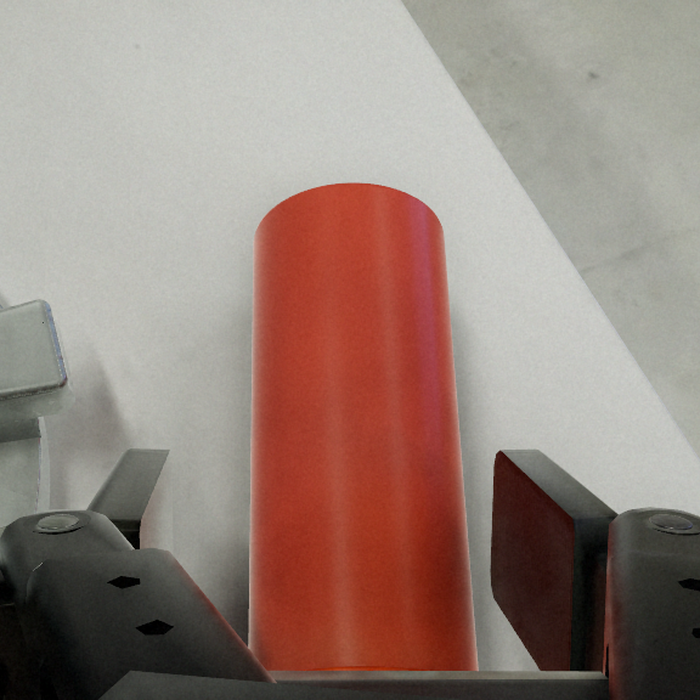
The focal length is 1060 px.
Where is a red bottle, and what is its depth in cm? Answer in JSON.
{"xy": [389, 503], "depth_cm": 15.2}
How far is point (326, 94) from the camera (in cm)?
23.7
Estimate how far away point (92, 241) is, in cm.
21.2
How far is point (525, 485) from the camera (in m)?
0.136
